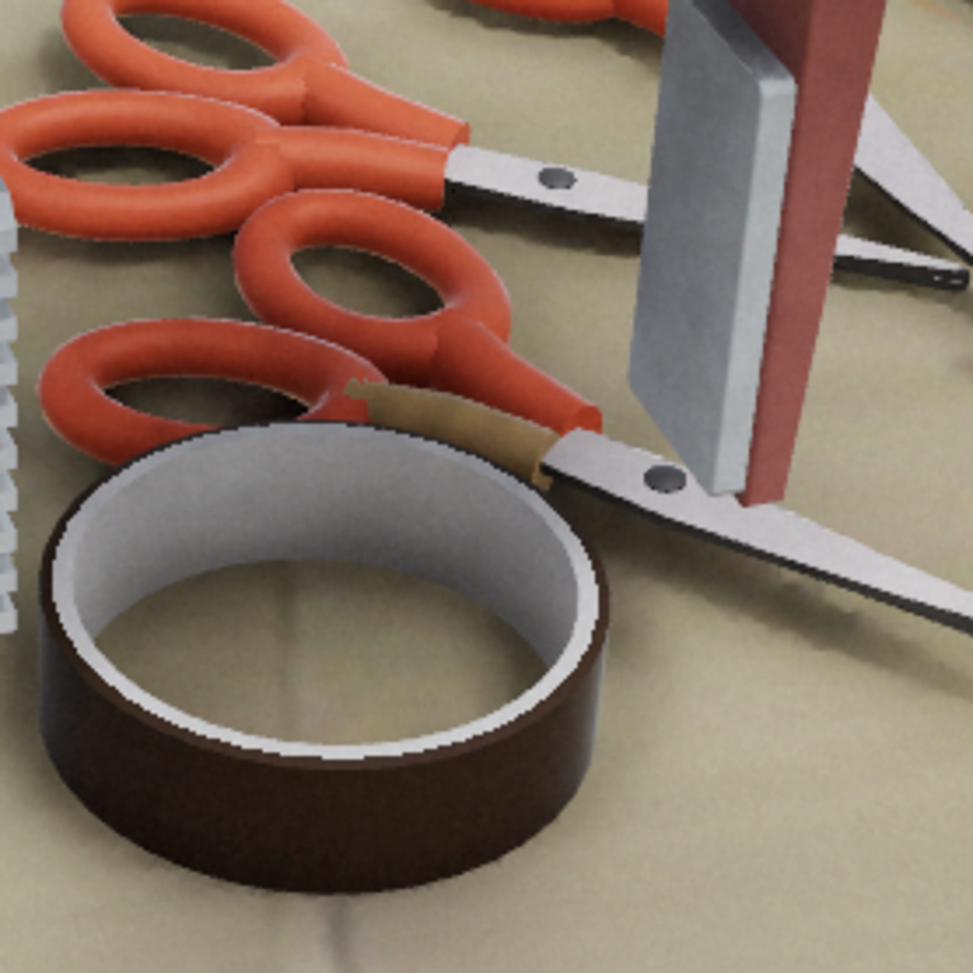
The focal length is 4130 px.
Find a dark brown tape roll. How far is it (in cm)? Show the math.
Position in the image: (239, 810)
Opposite edges: (39, 658), (605, 658)
Apparent size = 605 - 39 = 566 px
Real size: about 4.7 cm
Distance = focal length * real size / apparent size = 4130 * 4.7 / 566 = 34.3 cm
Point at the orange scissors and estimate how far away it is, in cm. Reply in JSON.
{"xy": [439, 379], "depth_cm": 39.1}
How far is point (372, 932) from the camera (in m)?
0.34
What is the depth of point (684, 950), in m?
0.34
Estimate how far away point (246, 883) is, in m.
0.34
